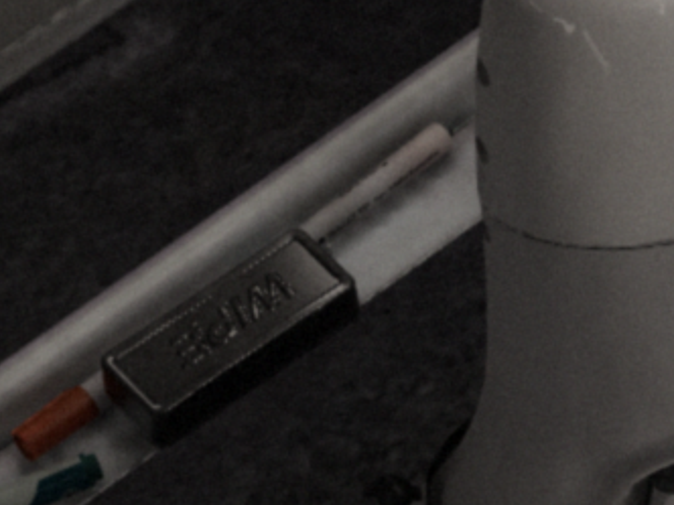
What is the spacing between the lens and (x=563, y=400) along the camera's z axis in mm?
1819

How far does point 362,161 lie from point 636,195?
2.694 feet

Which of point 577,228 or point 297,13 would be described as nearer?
point 577,228

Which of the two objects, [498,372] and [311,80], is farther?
[311,80]

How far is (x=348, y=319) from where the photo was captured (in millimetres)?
2511

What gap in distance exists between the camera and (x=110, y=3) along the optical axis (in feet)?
7.85

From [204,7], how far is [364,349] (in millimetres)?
394

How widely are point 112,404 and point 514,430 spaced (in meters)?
0.70

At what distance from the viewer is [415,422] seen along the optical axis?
3.53 m

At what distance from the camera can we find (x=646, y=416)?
5.942ft

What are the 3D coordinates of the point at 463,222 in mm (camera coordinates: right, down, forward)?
(64, -15, 2565)

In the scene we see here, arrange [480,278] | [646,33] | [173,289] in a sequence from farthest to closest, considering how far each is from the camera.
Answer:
[480,278]
[173,289]
[646,33]

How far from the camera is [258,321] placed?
97.96 inches

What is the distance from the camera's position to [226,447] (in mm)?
3541

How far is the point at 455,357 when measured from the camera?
3.56 metres

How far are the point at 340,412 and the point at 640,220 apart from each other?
1775mm

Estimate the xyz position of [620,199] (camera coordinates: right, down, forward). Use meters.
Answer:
(0.099, -0.018, 1.774)
